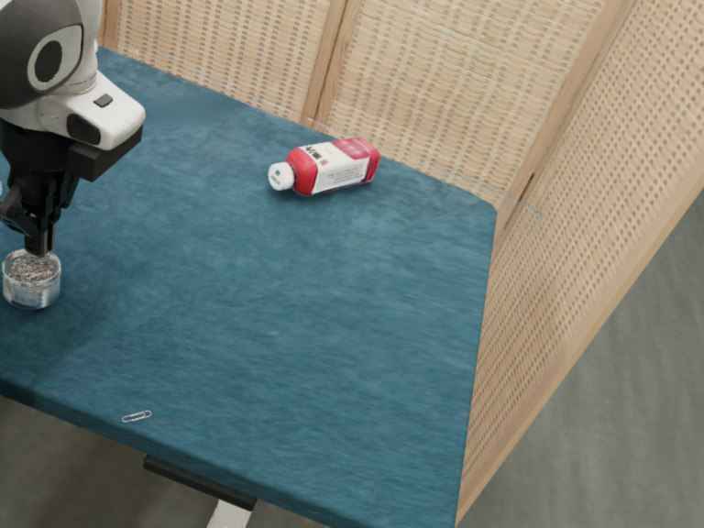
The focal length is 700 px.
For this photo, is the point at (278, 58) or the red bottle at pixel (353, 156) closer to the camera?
the red bottle at pixel (353, 156)
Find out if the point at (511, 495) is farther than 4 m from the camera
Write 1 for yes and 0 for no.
0
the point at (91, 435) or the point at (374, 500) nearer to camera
the point at (374, 500)
